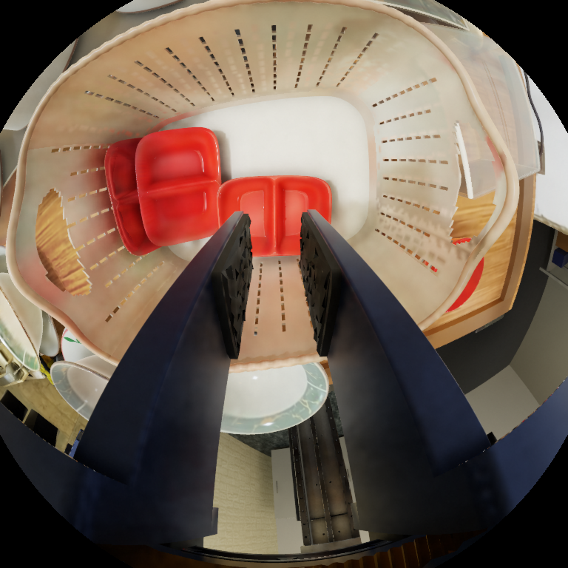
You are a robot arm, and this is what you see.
For the next grasp on the beige plastic basket at [330, 137], shift left or shift right?
Answer:
Right, that's it.
In the gripper's own coordinates, how far up or down is the red sauce dish at [180, 191] from its approach axis?
Answer:
Should be 0.017 meters up.
What's the depth to the red sauce dish at [180, 191]?
Answer:
I'd say 0.145 meters.
Does the red sauce dish at [180, 191] appear on the left or right relative to the tool tip?
Answer:
Left, as far as I can tell.
How far should you strafe to line up with the surface at [344, 197]?
Answer:
About 0.057 meters right, I think.
